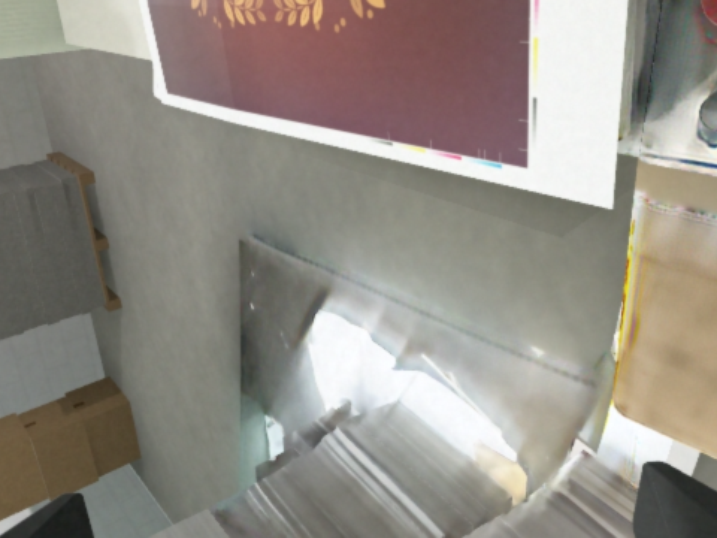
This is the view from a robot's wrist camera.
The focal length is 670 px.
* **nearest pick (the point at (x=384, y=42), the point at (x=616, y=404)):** the point at (x=384, y=42)
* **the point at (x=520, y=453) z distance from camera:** 195.4 cm
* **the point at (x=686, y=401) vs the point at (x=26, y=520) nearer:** the point at (x=26, y=520)
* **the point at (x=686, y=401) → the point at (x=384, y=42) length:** 39.6 cm
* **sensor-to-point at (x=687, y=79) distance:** 40.7 cm
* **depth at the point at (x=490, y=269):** 183.0 cm
